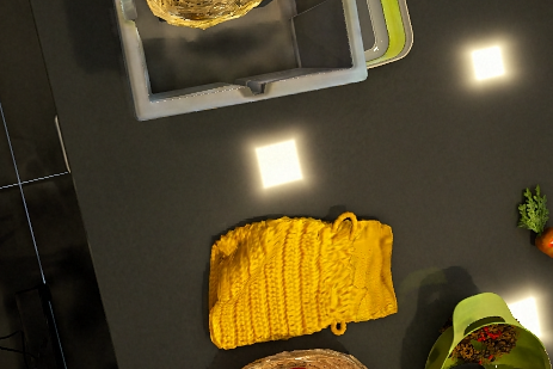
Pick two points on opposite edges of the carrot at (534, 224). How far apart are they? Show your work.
True size ≈ 9.8 cm
Edge pixels: (527, 187), (540, 250)
Apparent size = √((540 - 527)² + (250 - 187)²) = 64 px
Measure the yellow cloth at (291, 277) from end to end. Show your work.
True size ≈ 26.5 cm
Edge pixels: (209, 288), (390, 265)
Apparent size = √((390 - 209)² + (288 - 265)²) = 182 px
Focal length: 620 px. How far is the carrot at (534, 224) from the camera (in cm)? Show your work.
Depth = focal length × true size / apparent size = 620 × 9.8 / 64 = 94.9 cm
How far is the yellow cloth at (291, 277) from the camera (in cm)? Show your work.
Depth = focal length × true size / apparent size = 620 × 26.5 / 182 = 90.3 cm
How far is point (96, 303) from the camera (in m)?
1.73
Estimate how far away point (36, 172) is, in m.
1.69
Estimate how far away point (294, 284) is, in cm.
87.8
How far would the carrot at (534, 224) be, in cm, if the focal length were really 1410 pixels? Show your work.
Depth = focal length × true size / apparent size = 1410 × 9.8 / 64 = 215.9 cm
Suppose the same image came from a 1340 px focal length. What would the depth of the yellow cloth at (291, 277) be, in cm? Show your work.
Depth = focal length × true size / apparent size = 1340 × 26.5 / 182 = 195.1 cm
